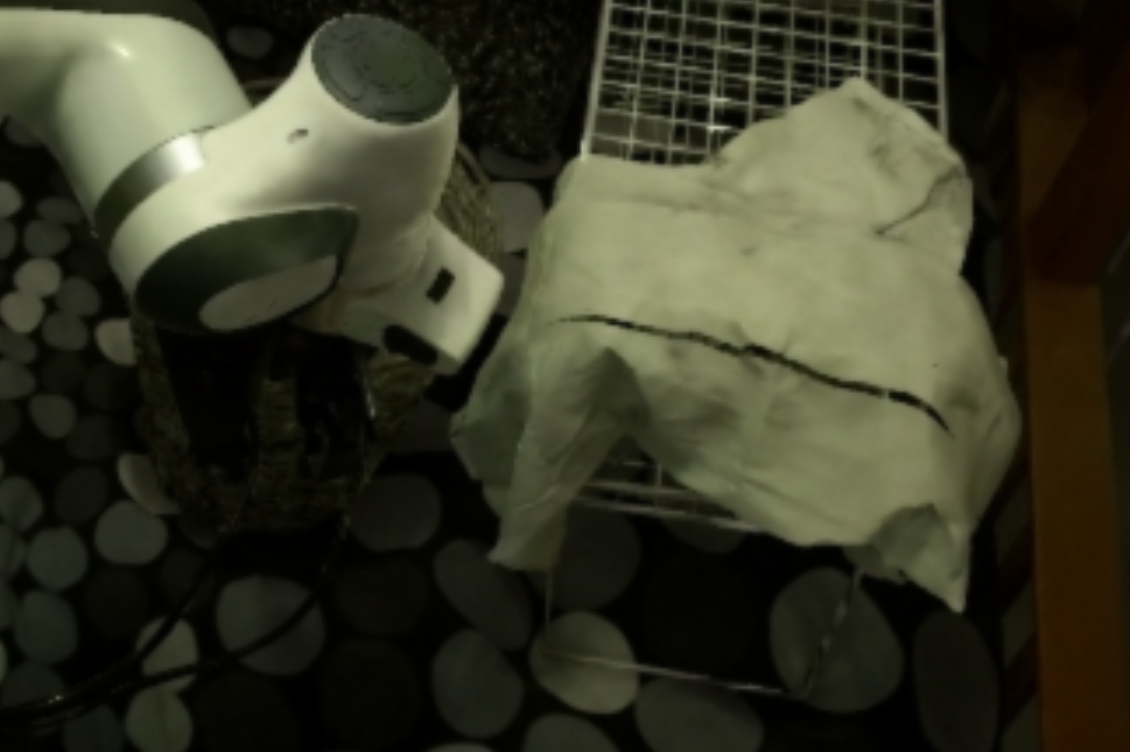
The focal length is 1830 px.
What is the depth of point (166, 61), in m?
0.863
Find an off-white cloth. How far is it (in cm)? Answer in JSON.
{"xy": [886, 204], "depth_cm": 123.0}
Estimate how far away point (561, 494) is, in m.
1.233
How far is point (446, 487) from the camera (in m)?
1.452
